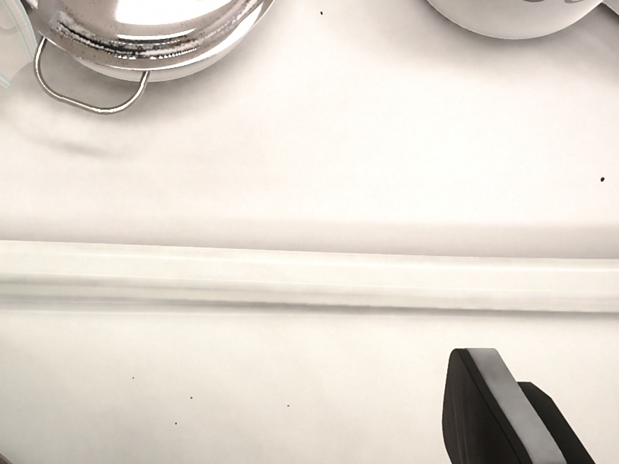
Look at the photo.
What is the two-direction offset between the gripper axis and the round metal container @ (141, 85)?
2.1 cm left, 2.2 cm up
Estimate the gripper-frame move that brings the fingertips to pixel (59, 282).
4.7 cm left, 3.7 cm down, 11.2 cm forward
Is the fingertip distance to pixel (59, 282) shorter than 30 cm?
Yep
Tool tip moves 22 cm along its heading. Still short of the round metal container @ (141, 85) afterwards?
Nope
